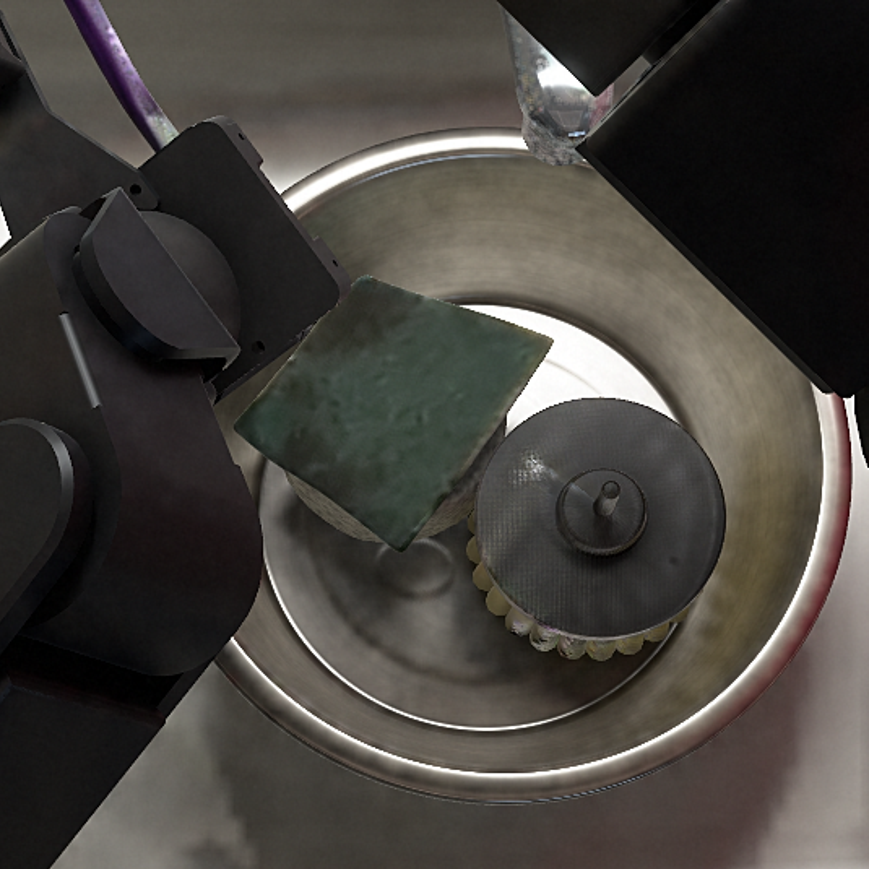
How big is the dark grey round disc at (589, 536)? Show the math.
Real span ≈ 9.9 cm
Opposite edges: (534, 647), (654, 409)
Span in the image = √((654 − 534)² + (647 − 409)²) = 267 px
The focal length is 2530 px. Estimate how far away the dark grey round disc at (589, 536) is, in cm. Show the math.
Distance from the camera = focal length × real span / span in the image = 2530 × 9.9 / 267 = 93.8 cm
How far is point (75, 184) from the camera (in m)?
0.73
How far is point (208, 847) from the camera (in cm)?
94.5
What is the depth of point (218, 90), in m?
1.01
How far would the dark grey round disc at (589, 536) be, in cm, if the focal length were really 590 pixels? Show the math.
Distance from the camera = focal length × real span / span in the image = 590 × 9.9 / 267 = 21.9 cm
